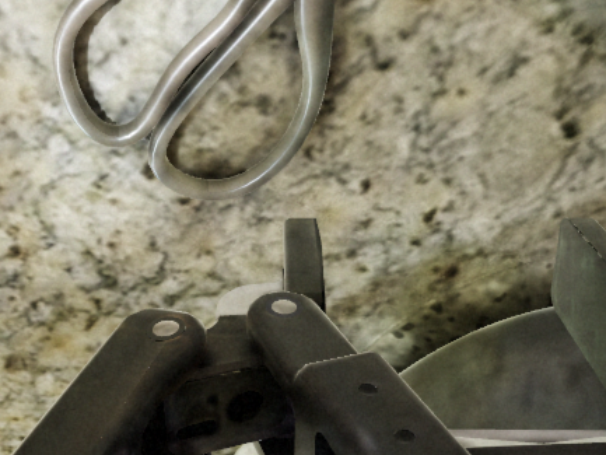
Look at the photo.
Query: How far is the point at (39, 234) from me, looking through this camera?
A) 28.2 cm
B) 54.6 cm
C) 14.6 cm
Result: A
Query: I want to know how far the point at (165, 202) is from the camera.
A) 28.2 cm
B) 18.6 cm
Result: A
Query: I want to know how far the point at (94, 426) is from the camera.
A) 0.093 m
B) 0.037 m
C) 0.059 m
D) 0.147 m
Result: A
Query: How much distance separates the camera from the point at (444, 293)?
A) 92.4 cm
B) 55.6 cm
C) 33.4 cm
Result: C
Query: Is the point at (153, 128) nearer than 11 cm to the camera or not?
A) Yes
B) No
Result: B
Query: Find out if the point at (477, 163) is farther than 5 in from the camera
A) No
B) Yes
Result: B
